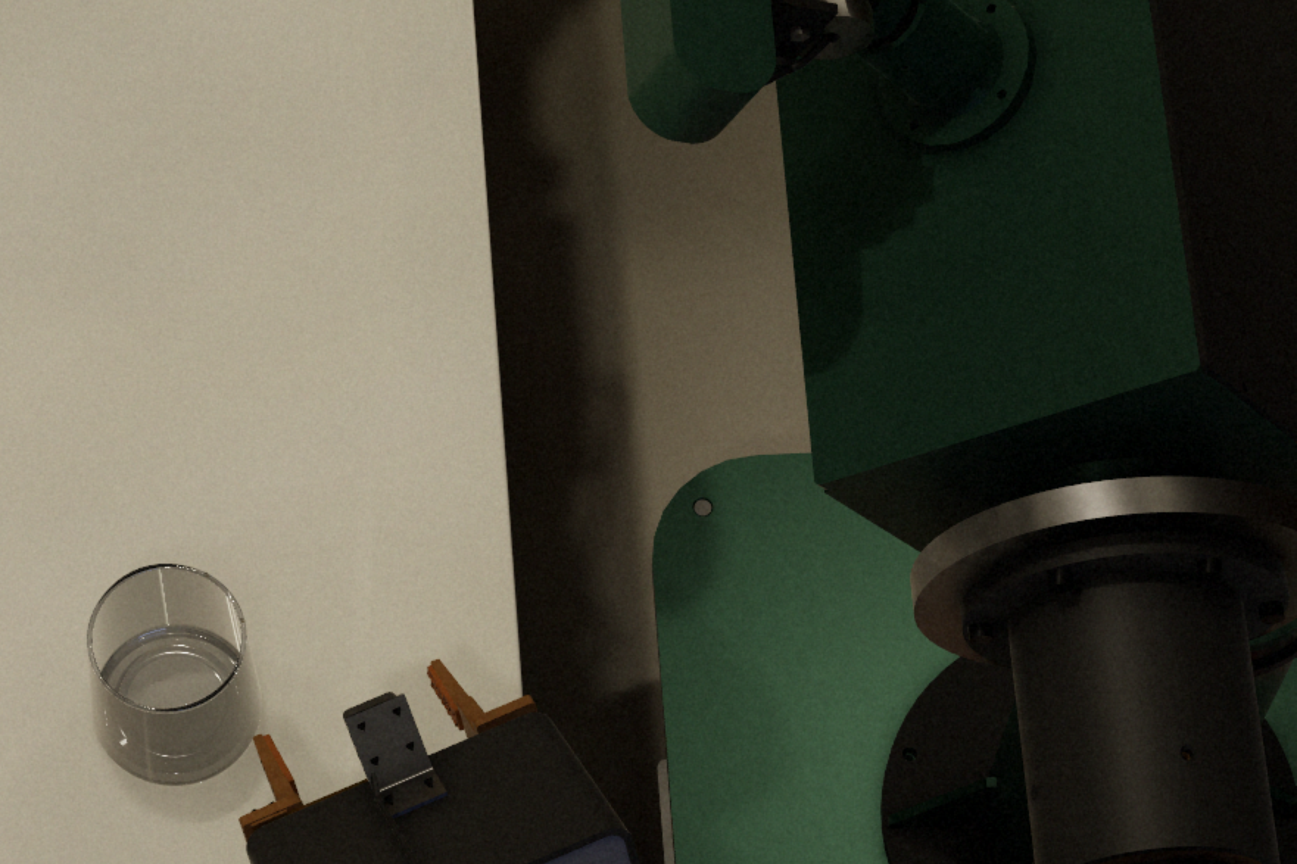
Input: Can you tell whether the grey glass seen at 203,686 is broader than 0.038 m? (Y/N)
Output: Y
